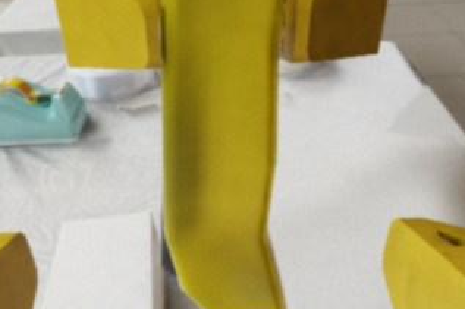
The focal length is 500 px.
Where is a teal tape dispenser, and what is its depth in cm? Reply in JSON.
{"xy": [0, 116], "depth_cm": 46.0}
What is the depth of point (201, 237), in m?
0.131
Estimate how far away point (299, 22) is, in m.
0.097
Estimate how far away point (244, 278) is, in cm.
14.1
